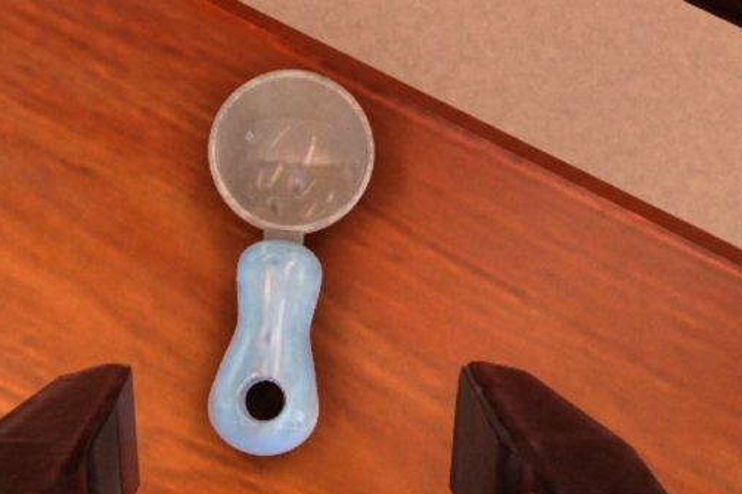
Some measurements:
**Question:** How far does the arm still need to advance before the fingertips are even with the scoop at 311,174 in centimeters? Number only.
**Answer:** 7.1

**Question:** How should the jaws travel relative to themselves to get to the spot at 254,161 in centimeters?
**Answer:** 0.9 to the left, 3.6 up and 7.1 forward

**Question:** What is the lateral distance, with direction, from the gripper tips to the scoop in centimeters?
**Answer:** 0.4 to the right

**Question:** How far forward until the jaws are level with the spot at 357,319 in centimeters? Number only.
**Answer:** 5.5

